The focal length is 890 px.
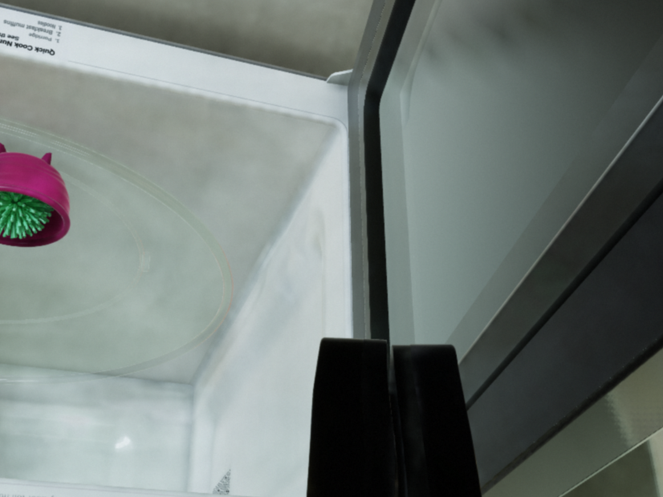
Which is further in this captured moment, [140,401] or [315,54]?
[140,401]

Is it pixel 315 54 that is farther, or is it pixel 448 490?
pixel 315 54

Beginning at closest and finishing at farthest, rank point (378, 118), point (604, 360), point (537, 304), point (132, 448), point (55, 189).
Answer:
point (604, 360) < point (537, 304) < point (378, 118) < point (55, 189) < point (132, 448)

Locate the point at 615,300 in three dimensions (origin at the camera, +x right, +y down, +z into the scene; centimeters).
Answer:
(5.5, 1.0, 17.1)

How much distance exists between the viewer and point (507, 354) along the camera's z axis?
224 mm

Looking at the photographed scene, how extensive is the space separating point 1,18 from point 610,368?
0.390m

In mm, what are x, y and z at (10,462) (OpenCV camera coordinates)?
(-272, 182, 759)

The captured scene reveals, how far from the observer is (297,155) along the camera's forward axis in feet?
1.731

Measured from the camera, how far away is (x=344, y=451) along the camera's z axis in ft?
0.264

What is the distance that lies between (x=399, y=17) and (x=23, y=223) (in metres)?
0.228

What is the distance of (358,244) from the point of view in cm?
43.5

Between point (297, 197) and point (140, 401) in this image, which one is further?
point (140, 401)

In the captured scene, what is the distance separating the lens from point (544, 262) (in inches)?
8.09

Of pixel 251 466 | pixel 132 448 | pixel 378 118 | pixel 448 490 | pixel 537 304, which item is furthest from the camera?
pixel 132 448

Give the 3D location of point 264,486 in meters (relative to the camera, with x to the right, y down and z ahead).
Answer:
(-0.044, 0.156, 0.584)

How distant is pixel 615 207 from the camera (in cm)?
17.3

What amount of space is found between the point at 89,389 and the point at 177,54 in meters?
0.417

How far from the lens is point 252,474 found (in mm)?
620

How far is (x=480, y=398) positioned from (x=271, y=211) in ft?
1.159

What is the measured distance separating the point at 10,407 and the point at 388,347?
1.663ft

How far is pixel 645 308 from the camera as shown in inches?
6.27

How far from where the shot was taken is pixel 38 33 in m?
0.461

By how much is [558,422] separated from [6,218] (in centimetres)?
36.8
